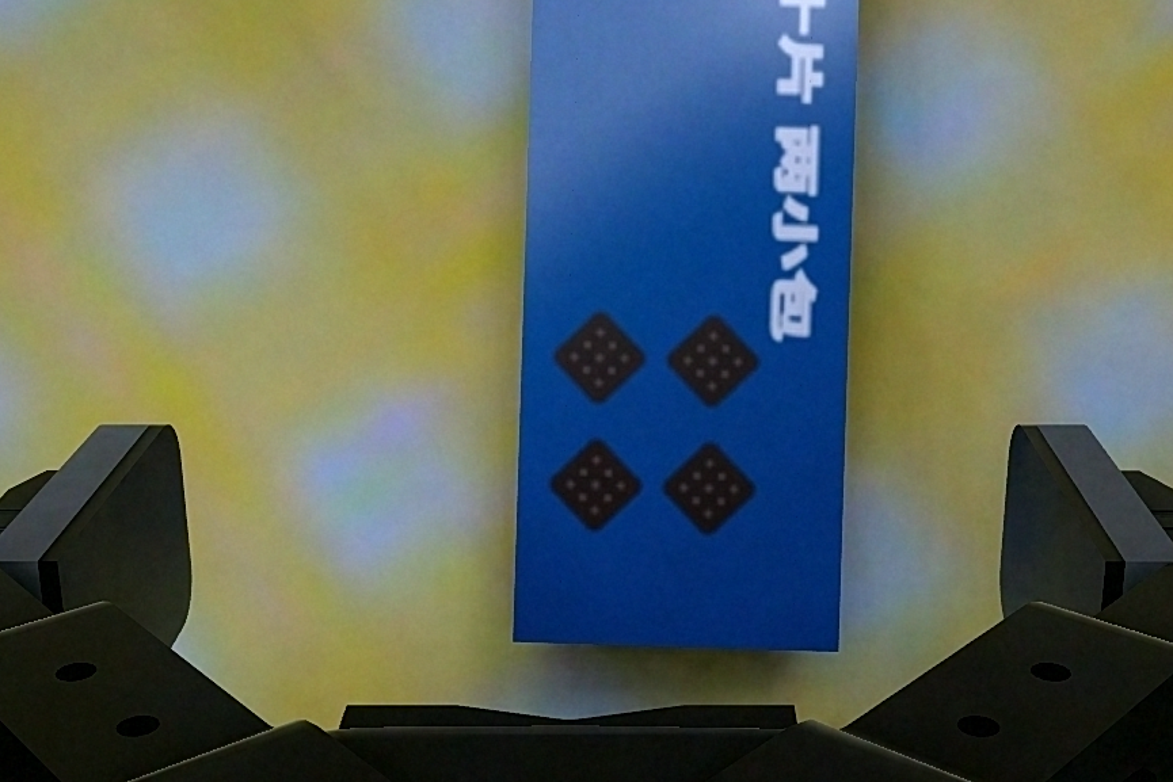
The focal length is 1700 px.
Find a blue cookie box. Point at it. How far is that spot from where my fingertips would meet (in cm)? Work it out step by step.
Where the fingertips would meet: at (596, 491), depth ≈ 18.3 cm
Blue cookie box: at (627, 239), depth ≈ 24.0 cm
Forward = object depth - fingertip depth = 24.0 - 18.3 = 5.7 cm
Right of the fingertips ≈ 0.3 cm
Down from the fingertips ≈ -3.3 cm
Total distance = sqrt(forward^2 + right^2 + down^2) = sqrt(5.7^2 + 0.3^2 + (-3.3)^2) = 6.6 cm
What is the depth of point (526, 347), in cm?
24.0
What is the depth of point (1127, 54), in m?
0.29
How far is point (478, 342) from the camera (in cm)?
28.7
